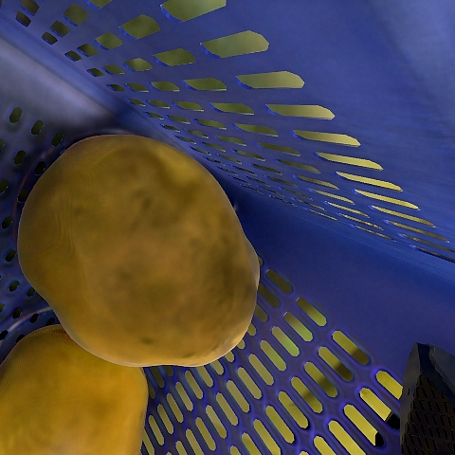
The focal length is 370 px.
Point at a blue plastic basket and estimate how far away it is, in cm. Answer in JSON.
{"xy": [433, 135], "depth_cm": 4.0}
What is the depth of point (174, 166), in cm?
9.6
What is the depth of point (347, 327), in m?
0.122
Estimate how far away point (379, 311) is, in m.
0.117
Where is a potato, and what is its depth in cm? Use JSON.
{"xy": [122, 286], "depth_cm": 8.8}
